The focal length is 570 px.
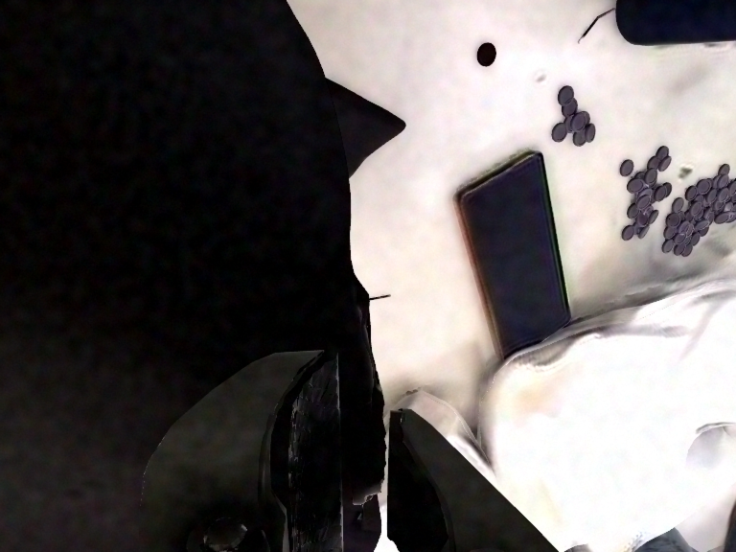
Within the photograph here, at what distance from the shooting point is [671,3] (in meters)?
0.373

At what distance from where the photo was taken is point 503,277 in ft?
1.440

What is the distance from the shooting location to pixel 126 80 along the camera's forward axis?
101 millimetres

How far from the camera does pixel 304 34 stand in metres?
0.095

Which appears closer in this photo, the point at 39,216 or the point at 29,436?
the point at 39,216

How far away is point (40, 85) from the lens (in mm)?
102

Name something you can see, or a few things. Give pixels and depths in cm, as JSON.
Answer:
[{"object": "black smartphone", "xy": [509, 193], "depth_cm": 41.1}]

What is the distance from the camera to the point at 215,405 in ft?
0.265

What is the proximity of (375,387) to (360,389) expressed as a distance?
1.4cm

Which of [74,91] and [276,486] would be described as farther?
[74,91]

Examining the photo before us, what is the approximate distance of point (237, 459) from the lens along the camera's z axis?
0.247 feet

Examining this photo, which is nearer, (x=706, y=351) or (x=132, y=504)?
(x=132, y=504)

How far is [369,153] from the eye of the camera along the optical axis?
0.356 metres

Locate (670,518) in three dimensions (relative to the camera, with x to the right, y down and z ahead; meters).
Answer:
(0.330, 0.265, 0.619)

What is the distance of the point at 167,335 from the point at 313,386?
0.154 ft

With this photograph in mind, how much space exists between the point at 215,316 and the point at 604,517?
1.654ft

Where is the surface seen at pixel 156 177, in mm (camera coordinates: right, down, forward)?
(-40, -18, 106)

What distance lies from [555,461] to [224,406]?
46.1 cm
